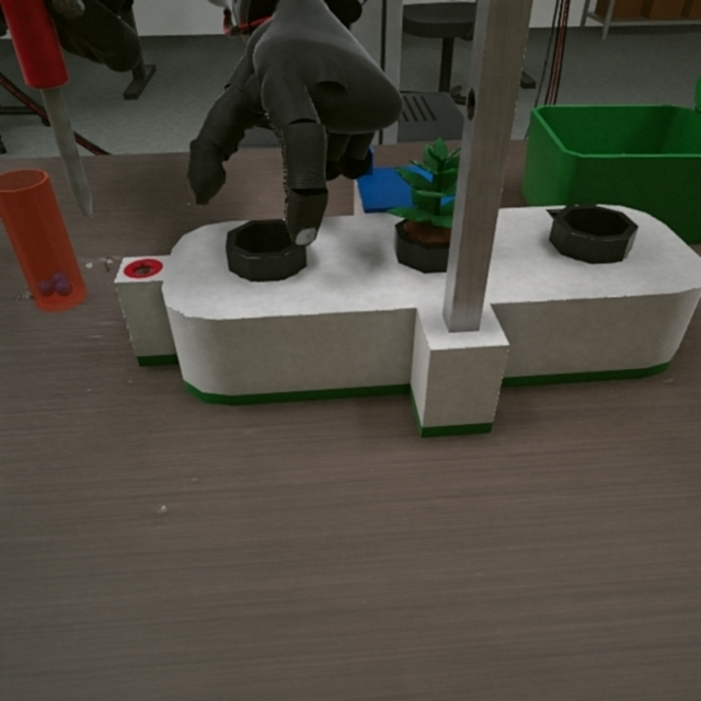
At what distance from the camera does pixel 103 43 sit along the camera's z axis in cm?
28.7

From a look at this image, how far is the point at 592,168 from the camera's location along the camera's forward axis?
458mm

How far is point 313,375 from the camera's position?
347 millimetres

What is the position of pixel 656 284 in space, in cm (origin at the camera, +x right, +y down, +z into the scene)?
(17.3, -3.8, 34.1)

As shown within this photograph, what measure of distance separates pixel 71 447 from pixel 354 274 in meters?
0.185

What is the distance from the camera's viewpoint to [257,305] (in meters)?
0.326

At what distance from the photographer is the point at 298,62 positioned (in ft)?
1.046

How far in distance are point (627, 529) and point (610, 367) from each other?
0.110m

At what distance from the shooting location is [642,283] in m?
0.342

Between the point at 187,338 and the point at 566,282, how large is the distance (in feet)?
0.708

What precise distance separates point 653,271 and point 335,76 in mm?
212

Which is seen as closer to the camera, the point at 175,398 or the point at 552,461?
the point at 552,461

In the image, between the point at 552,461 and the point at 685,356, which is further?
the point at 685,356

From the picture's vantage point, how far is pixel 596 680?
0.237 metres

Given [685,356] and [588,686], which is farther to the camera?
[685,356]

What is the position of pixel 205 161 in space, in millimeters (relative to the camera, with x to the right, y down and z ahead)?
(-84, -110, 350)

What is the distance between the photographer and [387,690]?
0.769 feet

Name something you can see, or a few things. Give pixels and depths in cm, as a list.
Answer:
- octagonal black holder [599,223]: 38.3 cm
- vial [50,241]: 40.4 cm
- red handle [38,56]: 27.3 cm
- potted plant [418,233]: 35.2 cm
